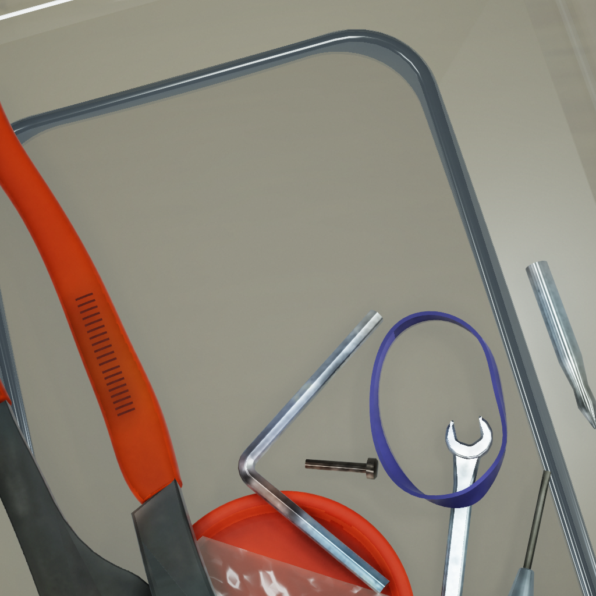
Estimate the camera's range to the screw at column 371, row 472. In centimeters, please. 50.5 cm
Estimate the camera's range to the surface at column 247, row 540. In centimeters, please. 50.4 cm
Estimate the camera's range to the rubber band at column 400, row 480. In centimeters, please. 50.2 cm
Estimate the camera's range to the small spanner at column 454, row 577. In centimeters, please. 49.7 cm
